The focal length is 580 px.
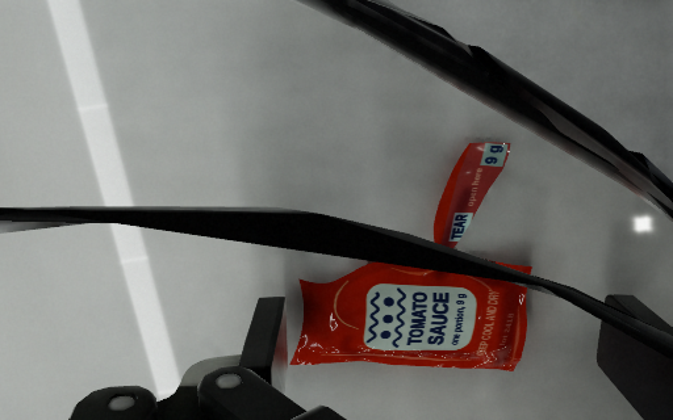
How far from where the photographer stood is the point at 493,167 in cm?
15.9

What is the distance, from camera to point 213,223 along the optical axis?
5.5 centimetres

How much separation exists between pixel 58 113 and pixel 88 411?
85 millimetres

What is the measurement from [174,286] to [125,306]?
16 mm

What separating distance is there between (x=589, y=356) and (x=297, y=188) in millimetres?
105

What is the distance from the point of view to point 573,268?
171mm

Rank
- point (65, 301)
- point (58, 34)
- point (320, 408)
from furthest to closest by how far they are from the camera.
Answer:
1. point (65, 301)
2. point (58, 34)
3. point (320, 408)

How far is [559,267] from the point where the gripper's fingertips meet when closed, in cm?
3.9

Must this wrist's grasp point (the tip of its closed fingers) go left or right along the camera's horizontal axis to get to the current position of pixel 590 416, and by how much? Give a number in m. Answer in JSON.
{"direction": "right", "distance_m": 0.053}

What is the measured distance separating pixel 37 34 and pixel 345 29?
0.078m

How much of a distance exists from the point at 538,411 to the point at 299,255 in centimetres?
9.3

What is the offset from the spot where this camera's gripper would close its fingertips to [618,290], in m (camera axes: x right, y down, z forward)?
(0.056, -0.004, 0.004)

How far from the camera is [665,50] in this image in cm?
15.3

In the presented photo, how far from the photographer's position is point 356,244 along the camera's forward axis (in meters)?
0.059

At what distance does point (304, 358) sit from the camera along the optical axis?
170 millimetres

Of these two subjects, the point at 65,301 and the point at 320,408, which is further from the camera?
the point at 65,301

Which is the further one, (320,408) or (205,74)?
(205,74)

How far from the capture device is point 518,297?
16.6cm

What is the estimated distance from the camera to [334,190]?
0.161 m

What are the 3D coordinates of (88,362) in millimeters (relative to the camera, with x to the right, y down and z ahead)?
(-74, 46, 173)

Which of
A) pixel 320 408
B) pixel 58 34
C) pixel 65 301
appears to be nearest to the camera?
pixel 320 408

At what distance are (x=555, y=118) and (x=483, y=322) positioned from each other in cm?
11.8

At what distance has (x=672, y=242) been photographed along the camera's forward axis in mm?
171

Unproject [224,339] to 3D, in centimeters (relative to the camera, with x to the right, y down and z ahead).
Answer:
(-3.4, 3.9, 17.3)

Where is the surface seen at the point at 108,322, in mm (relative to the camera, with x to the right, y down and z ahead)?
(-67, 33, 170)

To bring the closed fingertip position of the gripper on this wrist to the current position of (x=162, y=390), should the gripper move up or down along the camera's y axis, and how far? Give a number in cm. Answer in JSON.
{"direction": "down", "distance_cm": 2.7}

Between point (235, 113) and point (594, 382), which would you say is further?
point (594, 382)
